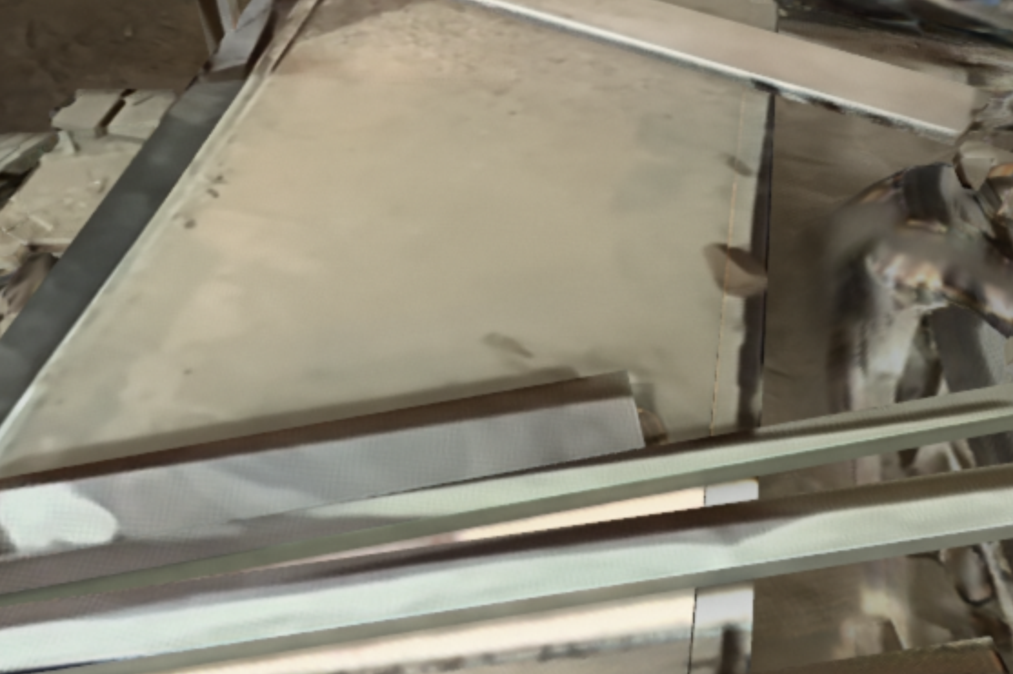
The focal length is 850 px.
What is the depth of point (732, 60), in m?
0.971
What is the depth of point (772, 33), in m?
1.008
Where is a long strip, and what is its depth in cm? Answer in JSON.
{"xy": [950, 665], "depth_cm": 53.9}
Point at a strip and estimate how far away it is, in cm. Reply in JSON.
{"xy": [819, 438], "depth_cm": 64.7}
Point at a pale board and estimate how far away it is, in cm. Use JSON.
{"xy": [68, 509], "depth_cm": 56.7}
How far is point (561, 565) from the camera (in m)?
0.571
